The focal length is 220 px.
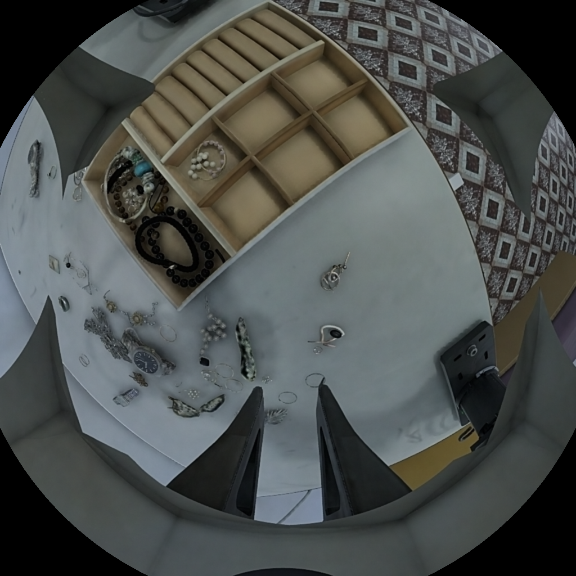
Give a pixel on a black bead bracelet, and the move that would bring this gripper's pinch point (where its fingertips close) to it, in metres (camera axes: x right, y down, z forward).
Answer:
[194,281], offset (-0.073, -0.055, 0.062)

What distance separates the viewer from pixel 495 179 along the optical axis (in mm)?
692

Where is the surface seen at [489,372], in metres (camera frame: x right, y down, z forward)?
(0.236, 0.099, 0.168)

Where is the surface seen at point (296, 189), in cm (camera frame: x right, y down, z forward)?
(0.6, -6.6, 13.8)

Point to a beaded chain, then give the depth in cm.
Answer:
[202,360], 19.7 cm

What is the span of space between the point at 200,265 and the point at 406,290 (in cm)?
16.7

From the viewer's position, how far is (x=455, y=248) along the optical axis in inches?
5.84

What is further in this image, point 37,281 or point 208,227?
point 37,281

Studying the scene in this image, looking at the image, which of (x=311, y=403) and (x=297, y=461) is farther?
(x=297, y=461)

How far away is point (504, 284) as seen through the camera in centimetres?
89.6

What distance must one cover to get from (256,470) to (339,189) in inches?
6.64

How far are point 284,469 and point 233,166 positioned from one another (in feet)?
1.40

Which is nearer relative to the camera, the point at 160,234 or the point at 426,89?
the point at 160,234

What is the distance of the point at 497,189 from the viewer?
2.333 ft

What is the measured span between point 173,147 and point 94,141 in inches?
5.64

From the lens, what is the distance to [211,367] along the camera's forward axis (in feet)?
0.67

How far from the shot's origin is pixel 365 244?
0.15 meters

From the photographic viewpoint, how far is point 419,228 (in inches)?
5.73

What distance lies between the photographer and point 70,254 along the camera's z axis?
0.545 ft
